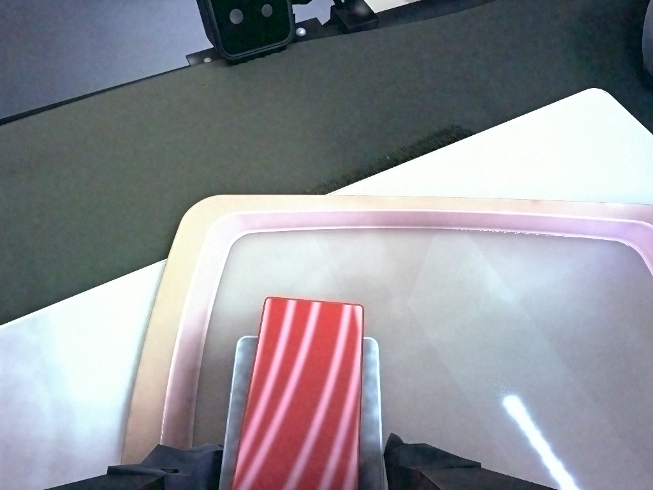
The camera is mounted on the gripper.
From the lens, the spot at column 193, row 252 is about 6.5 inches away.
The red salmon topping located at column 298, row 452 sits 3.3 inches from the camera.
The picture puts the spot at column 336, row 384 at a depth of 3.5 inches.
